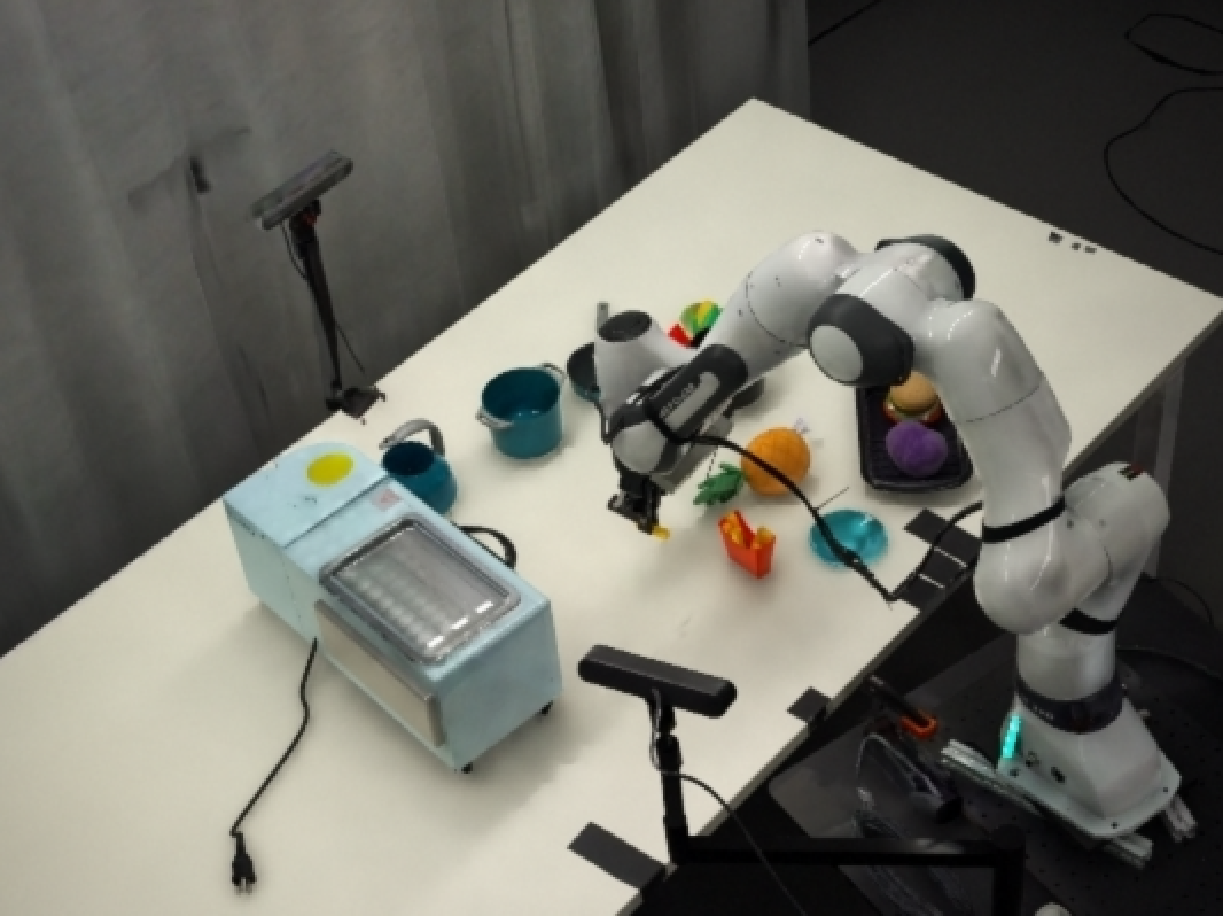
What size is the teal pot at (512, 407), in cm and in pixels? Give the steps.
True span: about 13.7 cm
Edges: (518, 458), (522, 367)
Span in pixels = sqrt((522 - 518)^2 + (458 - 367)^2) = 91 px
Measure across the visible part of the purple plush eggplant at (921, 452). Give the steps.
True span: about 8.5 cm
Edges: (888, 436), (942, 463)
Span in pixels = sqrt((942 - 888)^2 + (463 - 436)^2) = 60 px
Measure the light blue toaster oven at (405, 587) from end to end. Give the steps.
True span: about 49.2 cm
Edges: (268, 467), (547, 713)
Span in pixels = sqrt((547 - 268)^2 + (713 - 467)^2) = 372 px
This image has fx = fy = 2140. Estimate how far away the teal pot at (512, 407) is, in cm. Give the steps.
Distance from the camera = focal length * true span / span in pixels = 2140 * 13.7 / 91 = 322.2 cm
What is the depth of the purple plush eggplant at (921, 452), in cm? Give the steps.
Distance from the camera = focal length * true span / span in pixels = 2140 * 8.5 / 60 = 303.2 cm
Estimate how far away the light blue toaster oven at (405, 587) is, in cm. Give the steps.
Distance from the camera = focal length * true span / span in pixels = 2140 * 49.2 / 372 = 283.0 cm
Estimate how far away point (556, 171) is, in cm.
364.0
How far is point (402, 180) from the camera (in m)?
3.32
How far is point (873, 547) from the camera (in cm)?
289.2
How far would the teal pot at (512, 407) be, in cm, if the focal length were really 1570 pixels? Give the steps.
Distance from the camera = focal length * true span / span in pixels = 1570 * 13.7 / 91 = 236.4 cm
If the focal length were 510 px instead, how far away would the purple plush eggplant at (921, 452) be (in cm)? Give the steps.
Distance from the camera = focal length * true span / span in pixels = 510 * 8.5 / 60 = 72.2 cm
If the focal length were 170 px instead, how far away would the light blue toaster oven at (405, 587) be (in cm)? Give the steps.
Distance from the camera = focal length * true span / span in pixels = 170 * 49.2 / 372 = 22.5 cm
